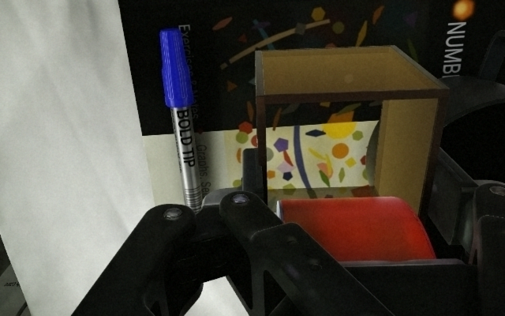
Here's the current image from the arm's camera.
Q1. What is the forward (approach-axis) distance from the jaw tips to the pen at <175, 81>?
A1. about 12.4 cm

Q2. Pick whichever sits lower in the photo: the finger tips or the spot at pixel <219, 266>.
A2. the spot at pixel <219, 266>

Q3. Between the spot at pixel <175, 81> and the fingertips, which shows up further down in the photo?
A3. the fingertips

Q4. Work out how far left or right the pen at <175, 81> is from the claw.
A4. 8.3 cm left

